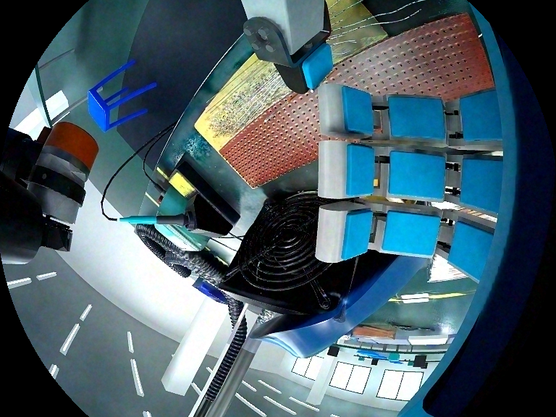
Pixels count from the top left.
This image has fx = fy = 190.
Depth reading at the yellow board @ (215,136)? No need to be exact.
0.25 m.
Estimate how far from the lens the black soldering iron stand @ (206,220) is. No need to be exact.
0.35 m.
What is the depth value of the spot at (157,171)? No need to be exact.
0.41 m.
